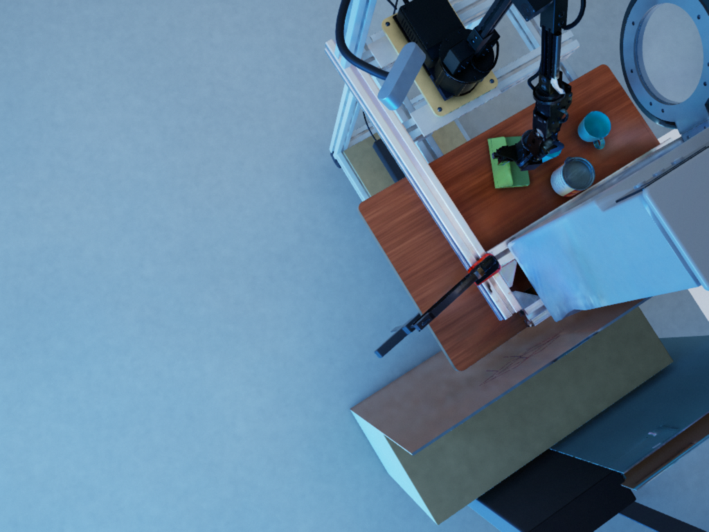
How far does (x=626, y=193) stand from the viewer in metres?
0.844

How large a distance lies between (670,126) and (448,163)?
39.5 cm

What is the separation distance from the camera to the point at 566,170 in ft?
3.959

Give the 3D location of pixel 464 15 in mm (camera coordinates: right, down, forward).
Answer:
(215, -490, 1242)

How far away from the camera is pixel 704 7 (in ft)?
3.172

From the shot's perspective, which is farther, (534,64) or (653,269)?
(534,64)

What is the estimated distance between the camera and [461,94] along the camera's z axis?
46.88 inches

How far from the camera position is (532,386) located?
4.407 ft

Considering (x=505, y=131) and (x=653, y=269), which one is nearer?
(x=653, y=269)

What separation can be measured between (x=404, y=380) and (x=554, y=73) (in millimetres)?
1051

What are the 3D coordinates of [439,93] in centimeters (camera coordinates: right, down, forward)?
(16.0, -32.5, 119.8)

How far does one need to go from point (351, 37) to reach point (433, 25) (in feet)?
0.586

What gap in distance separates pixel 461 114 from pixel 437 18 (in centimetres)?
18.0

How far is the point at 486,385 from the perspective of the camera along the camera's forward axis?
1138mm

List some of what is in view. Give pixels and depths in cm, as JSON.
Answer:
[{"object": "can", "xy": [558, 181], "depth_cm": 122.2}, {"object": "turquoise mug", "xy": [597, 125], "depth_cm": 126.7}, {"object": "washing machine", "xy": [586, 256], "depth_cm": 93.7}]

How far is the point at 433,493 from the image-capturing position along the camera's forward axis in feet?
4.223

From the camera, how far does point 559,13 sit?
2.807ft

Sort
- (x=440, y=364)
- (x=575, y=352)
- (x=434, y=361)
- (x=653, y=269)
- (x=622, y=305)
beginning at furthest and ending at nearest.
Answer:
(x=434, y=361) > (x=440, y=364) > (x=575, y=352) > (x=622, y=305) > (x=653, y=269)
